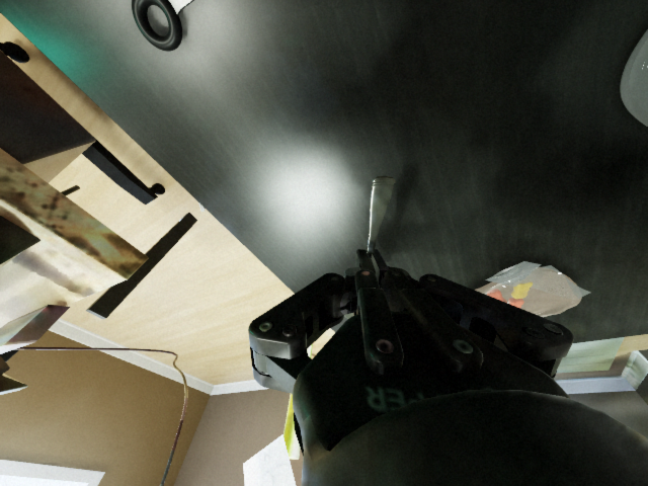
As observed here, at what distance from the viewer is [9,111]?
0.160m

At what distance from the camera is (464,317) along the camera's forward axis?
0.106 m

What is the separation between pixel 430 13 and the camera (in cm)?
10.8

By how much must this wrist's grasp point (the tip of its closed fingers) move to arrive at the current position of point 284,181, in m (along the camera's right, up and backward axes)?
(-0.066, 0.064, -0.001)

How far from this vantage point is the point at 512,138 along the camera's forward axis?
14.0 centimetres

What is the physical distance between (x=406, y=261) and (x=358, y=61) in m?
0.167

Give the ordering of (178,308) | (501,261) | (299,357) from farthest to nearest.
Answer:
1. (178,308)
2. (501,261)
3. (299,357)

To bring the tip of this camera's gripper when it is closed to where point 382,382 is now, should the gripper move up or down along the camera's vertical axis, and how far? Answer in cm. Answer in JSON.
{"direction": "down", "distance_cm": 2.7}

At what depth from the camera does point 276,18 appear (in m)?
0.113

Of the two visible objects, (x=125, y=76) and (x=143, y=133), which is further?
(x=143, y=133)

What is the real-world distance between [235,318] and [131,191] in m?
1.169

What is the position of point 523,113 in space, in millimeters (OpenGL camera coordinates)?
(121, 78, -131)

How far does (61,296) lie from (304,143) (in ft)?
0.925

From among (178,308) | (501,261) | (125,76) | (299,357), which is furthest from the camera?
(178,308)

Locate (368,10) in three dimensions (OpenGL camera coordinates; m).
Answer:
(0.022, 0.117, -0.109)

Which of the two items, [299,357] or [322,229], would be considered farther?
[322,229]

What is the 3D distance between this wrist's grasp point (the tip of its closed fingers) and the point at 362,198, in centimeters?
5.2

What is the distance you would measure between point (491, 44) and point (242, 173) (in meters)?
0.170

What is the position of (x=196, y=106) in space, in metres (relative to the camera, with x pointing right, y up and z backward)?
(-0.084, 0.090, -0.143)

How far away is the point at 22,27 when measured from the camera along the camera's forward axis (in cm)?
12.5

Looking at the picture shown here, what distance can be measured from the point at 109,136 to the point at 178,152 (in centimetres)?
108.4

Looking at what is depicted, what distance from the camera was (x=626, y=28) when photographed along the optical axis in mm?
106

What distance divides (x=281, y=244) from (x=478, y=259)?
0.192m

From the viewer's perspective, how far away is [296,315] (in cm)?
9.1

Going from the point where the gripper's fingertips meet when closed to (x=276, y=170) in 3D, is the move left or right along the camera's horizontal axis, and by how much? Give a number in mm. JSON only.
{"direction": "left", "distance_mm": 70}

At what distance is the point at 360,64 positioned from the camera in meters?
0.122
